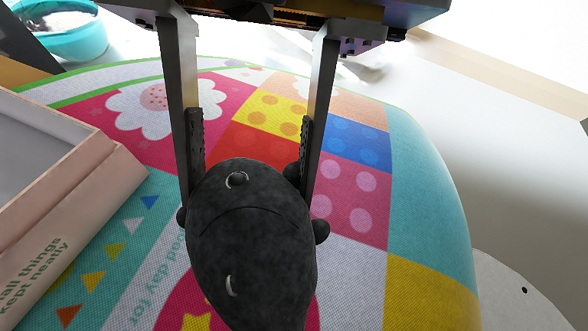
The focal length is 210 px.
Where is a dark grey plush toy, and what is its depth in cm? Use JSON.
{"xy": [252, 211], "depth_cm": 9.6}
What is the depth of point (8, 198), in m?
0.173
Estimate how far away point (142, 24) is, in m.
0.094
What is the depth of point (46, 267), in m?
0.144
